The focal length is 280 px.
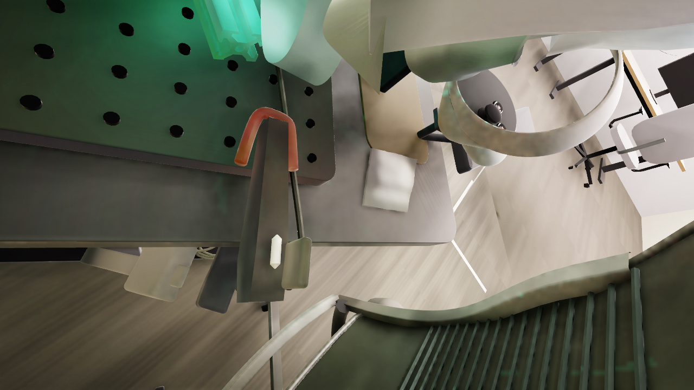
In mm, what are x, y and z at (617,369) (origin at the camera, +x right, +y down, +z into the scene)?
(174, 112, 179)

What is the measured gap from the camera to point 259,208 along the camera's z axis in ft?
0.44

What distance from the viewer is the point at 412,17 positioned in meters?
0.09

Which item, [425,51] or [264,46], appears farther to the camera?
[264,46]

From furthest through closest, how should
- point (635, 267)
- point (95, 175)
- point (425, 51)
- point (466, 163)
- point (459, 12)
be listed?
point (466, 163) → point (635, 267) → point (95, 175) → point (425, 51) → point (459, 12)

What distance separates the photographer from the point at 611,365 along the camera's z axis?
0.596 feet

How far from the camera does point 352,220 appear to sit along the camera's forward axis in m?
0.21

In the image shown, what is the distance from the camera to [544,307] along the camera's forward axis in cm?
29.9

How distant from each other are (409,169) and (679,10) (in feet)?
0.58

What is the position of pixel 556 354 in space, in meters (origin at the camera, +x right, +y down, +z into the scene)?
(0.180, 0.138, 0.240)

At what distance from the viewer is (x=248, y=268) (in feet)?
0.42

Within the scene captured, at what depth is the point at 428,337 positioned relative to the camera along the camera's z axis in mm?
426

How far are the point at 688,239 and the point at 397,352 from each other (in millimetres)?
370

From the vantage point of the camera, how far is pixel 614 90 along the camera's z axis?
0.516ft

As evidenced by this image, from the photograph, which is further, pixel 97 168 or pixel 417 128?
pixel 417 128

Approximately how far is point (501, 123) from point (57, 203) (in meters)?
0.27

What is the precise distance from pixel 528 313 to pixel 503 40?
0.32m
